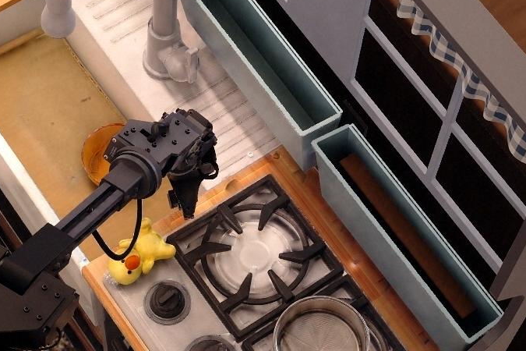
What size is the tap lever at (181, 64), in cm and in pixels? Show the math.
True span ≈ 3.9 cm
Edges: (179, 81), (185, 46)
Span in the image = sqrt((185 - 179)^2 + (81 - 46)^2) = 36 px
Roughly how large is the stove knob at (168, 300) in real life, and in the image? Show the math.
True span ≈ 3.5 cm
Edges: (155, 314), (179, 290)
Span in the image = sqrt((179 - 155)^2 + (314 - 290)^2) = 34 px
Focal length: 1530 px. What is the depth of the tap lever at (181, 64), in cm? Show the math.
Depth = focal length * true span / span in the image = 1530 * 3.9 / 36 = 165.8 cm
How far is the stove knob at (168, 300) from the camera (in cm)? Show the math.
Depth = focal length * true span / span in the image = 1530 * 3.5 / 34 = 157.5 cm
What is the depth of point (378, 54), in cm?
173.9
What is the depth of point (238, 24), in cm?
163.2
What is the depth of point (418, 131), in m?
1.76
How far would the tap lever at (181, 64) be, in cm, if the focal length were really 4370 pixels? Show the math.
Depth = focal length * true span / span in the image = 4370 * 3.9 / 36 = 473.4 cm
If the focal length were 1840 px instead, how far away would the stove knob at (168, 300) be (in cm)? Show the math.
Depth = focal length * true span / span in the image = 1840 * 3.5 / 34 = 189.4 cm
